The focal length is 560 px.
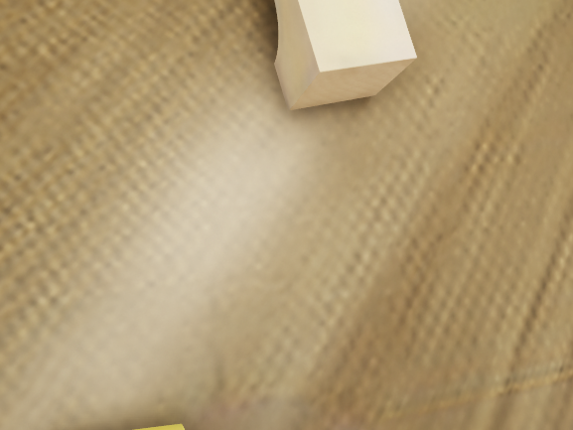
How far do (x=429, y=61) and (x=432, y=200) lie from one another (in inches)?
1.87

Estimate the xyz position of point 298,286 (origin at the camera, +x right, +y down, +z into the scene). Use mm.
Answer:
(4, 19, 155)

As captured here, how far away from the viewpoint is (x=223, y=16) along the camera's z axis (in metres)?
0.163

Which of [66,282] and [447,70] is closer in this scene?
[66,282]

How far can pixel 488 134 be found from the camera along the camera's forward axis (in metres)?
0.181

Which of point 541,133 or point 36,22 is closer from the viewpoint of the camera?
point 36,22

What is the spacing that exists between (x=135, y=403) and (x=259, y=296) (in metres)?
0.038

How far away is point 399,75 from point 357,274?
66 mm

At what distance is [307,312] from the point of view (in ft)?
0.507

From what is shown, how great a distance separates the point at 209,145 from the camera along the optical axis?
0.155m

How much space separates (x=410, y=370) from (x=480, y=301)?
32mm

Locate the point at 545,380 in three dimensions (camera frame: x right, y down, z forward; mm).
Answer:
(82, 53, 171)

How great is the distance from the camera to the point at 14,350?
5.35 inches

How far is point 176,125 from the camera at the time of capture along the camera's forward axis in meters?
0.154

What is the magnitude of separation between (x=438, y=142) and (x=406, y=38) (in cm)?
4.3

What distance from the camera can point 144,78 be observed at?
15.4cm

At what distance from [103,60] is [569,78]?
6.25 inches

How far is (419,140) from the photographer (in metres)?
0.174

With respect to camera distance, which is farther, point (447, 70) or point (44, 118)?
point (447, 70)

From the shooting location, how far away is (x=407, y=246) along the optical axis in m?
0.166

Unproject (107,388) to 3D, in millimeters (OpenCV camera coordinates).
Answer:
(-40, 40, 139)
